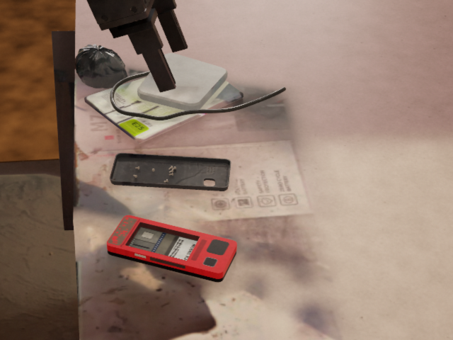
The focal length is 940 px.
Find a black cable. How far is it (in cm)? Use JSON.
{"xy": [134, 77], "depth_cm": 109.8}
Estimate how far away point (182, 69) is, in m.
1.106
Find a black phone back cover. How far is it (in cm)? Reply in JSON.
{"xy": [187, 175], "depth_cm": 96.7}
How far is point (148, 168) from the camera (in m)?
0.975
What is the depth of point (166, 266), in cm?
85.2
